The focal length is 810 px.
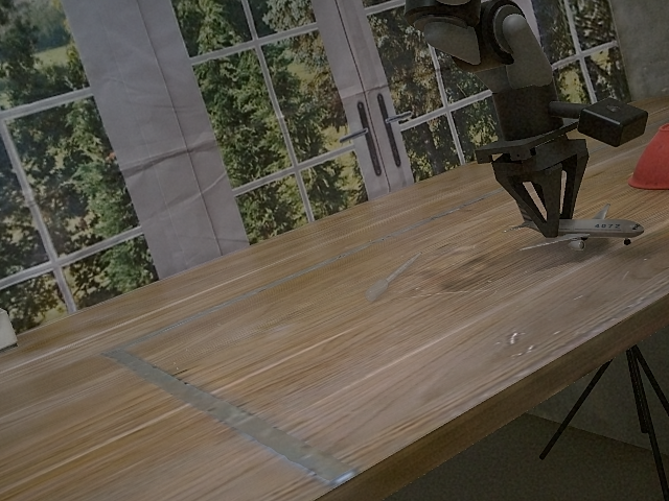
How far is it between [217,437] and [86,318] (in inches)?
21.05

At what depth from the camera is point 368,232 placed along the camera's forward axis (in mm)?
1106

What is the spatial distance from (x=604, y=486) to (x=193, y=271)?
1239mm

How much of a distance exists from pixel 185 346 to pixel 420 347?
0.908ft

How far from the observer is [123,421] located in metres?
0.645

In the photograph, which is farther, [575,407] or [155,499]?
[575,407]

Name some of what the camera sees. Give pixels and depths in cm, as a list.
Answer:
- clear plastic pipette (370, 295): 77.6 cm
- grey toy airplane (567, 233): 75.6 cm

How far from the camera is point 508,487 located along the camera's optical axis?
2.002 meters

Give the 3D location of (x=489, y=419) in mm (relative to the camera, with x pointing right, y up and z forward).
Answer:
(100, -108, 518)

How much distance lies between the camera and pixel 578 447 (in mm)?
2100

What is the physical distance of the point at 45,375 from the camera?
0.834m

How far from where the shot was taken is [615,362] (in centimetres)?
199.9

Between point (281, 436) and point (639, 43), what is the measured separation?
141.9 centimetres

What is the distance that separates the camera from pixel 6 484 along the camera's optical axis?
58.2 centimetres

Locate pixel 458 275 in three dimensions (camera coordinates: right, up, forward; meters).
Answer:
(0.122, -0.024, 0.796)

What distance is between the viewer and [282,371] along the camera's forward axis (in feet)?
2.170

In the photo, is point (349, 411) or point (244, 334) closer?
point (349, 411)

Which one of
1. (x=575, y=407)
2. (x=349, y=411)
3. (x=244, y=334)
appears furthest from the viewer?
(x=575, y=407)
